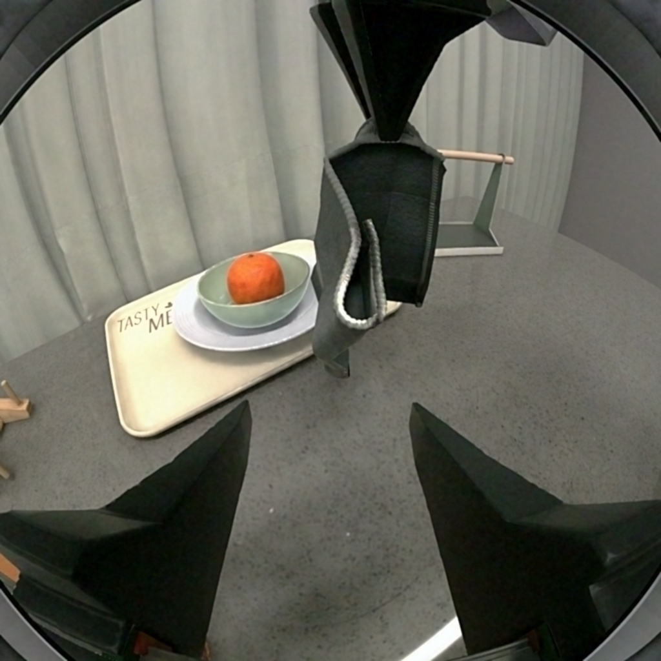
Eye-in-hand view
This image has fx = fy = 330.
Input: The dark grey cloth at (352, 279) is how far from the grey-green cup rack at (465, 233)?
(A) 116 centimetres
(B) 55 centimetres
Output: B
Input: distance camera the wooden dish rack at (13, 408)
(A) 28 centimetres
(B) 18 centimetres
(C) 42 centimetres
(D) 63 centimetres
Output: A
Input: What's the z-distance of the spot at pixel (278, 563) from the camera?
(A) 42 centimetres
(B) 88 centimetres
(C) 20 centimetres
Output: C
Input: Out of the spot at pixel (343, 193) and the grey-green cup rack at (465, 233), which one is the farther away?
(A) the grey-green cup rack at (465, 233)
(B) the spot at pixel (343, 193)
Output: A
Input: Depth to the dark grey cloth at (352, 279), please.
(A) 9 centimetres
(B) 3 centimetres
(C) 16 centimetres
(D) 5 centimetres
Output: C
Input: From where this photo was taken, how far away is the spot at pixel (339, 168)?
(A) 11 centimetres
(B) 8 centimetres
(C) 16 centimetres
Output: C
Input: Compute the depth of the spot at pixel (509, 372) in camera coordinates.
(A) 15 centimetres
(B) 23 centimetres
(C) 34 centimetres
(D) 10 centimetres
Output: C
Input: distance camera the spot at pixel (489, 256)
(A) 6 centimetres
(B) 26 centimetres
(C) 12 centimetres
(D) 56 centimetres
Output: D
